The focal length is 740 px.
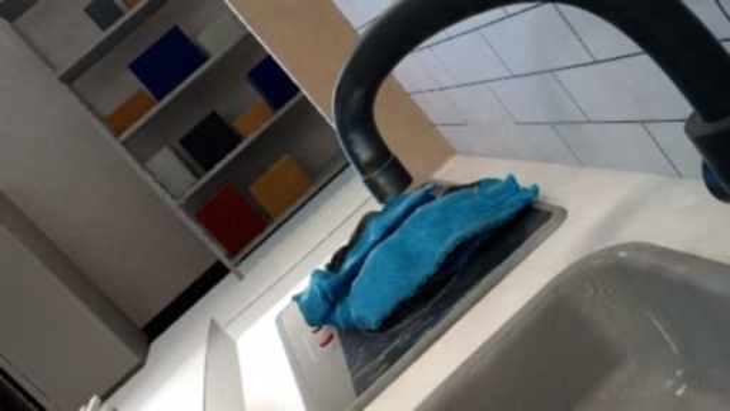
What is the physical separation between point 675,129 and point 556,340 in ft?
0.37

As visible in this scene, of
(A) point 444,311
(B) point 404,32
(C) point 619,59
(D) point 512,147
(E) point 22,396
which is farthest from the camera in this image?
(D) point 512,147

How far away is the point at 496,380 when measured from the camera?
355 millimetres

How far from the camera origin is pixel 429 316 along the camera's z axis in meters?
0.44

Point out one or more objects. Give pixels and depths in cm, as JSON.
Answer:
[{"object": "blue fabric", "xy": [438, 230], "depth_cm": 46.8}]

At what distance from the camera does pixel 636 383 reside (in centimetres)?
36.1

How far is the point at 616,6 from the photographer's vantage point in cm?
23.4

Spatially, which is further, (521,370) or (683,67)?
(521,370)

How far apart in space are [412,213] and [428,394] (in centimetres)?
17.9

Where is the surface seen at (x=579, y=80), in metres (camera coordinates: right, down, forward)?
(0.112, -0.065, 0.385)

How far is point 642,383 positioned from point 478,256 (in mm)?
131

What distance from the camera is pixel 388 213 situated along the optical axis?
52.7 centimetres

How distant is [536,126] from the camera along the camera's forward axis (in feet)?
1.58

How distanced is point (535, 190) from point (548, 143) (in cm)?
4.3

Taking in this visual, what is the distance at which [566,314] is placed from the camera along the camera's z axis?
35.9 cm

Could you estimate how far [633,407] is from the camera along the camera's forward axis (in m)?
0.35

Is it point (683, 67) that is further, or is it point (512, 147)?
point (512, 147)

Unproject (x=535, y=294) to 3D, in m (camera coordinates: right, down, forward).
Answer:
(0.085, 0.044, 0.368)
